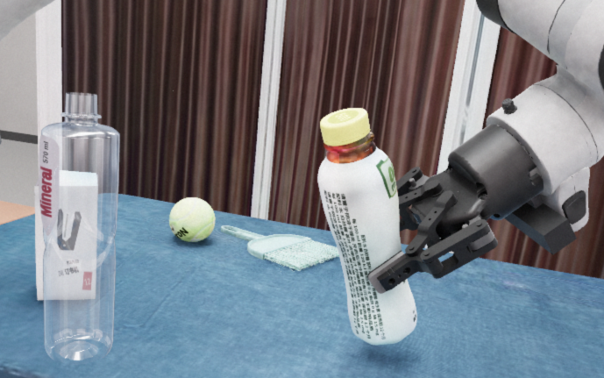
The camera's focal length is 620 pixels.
The yellow green ball at pixel (198, 213): more than 60 cm from the lens or not?
[A] No
[B] Yes
-> B
nearer the camera? the green hand brush at pixel (305, 256) or the white bottle at pixel (376, 320)
[A] the white bottle
[B] the green hand brush
-> A
Tell me the distance from the camera to the surface at (329, 369).
[A] 85.5 cm
[B] 38.2 cm
[C] 57.2 cm
[D] 25.5 cm
-> C
